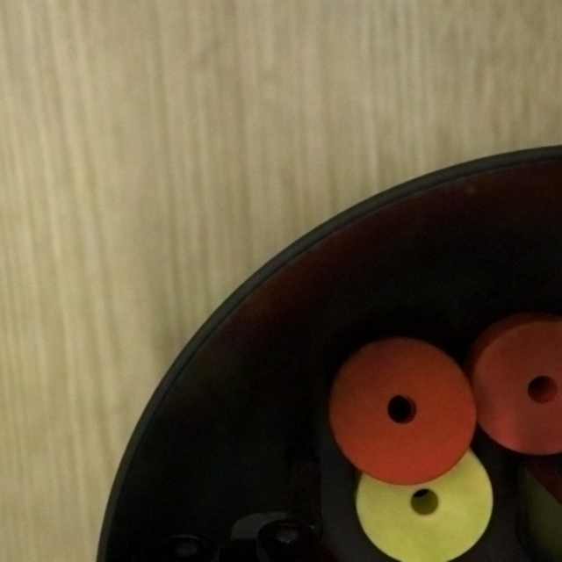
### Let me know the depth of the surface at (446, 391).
147 mm

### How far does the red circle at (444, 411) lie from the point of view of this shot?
146 mm

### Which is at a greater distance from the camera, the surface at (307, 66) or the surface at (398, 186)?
the surface at (307, 66)

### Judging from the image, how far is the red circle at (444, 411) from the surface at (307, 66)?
95 mm

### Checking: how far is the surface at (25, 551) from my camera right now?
179 mm

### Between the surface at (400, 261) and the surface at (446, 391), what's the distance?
34 mm

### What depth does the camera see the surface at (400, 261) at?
145 mm

